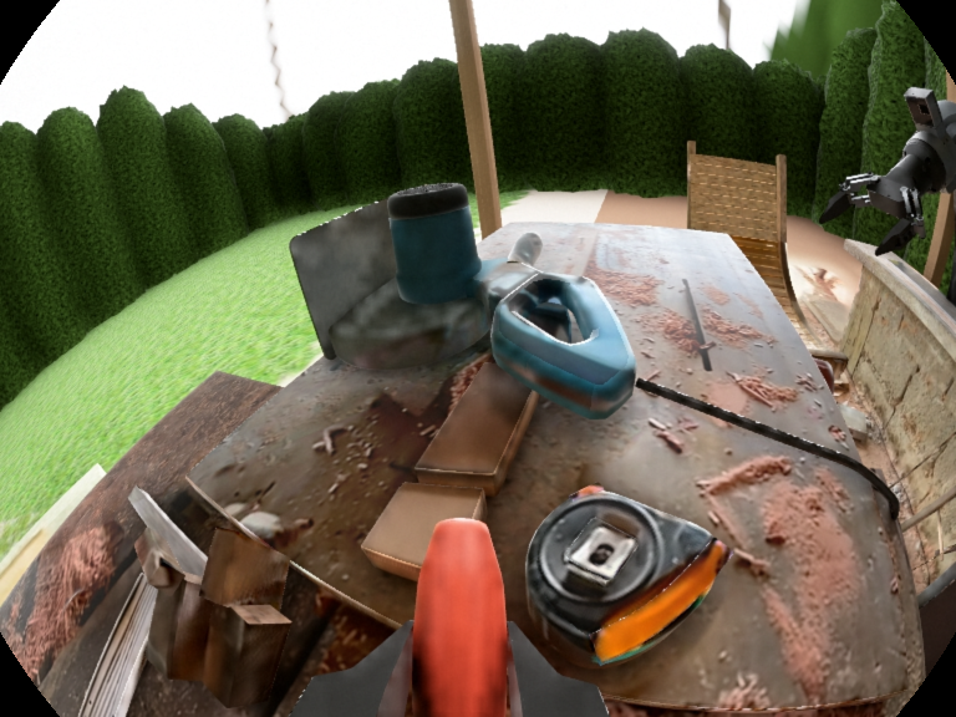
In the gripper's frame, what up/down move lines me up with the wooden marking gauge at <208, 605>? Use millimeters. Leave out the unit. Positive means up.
-60

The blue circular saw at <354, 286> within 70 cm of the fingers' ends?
Yes.

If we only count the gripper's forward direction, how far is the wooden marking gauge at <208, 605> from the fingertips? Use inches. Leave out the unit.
2.5

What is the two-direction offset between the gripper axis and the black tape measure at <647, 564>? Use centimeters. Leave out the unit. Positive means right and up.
(+7.6, -1.8)

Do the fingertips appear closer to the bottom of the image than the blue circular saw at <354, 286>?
Yes.

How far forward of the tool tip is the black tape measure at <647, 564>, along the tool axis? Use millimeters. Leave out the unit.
59

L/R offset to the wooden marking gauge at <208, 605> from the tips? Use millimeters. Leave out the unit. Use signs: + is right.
-137

